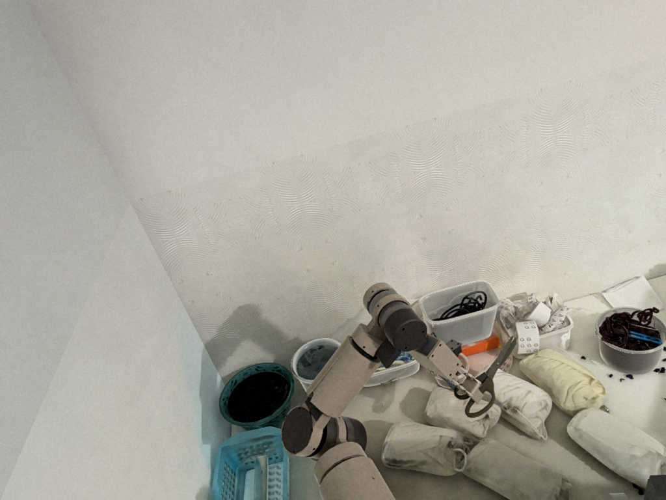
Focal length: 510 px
Q: Tell me how far into the scene the light blue basket located at (242, 441) sits, measured from the camera.
[A] 2.523 m
[B] 1.694 m
[C] 1.137 m
A: C
Q: Which object lies further away from the lens, the round green basket located at (278, 417) or point (88, 347)?
[A] point (88, 347)
[B] the round green basket located at (278, 417)
A: B
Q: Who's closer to the camera, point (541, 182) or point (112, 415)?
[A] point (541, 182)
[B] point (112, 415)
A: B
Q: Check whether the distance from the camera to point (39, 243) is below 0.32 m.
[A] Yes
[B] No
A: B
Q: Pick the nearer of point (136, 334) and point (97, 470).
[A] point (97, 470)
[B] point (136, 334)
A: A
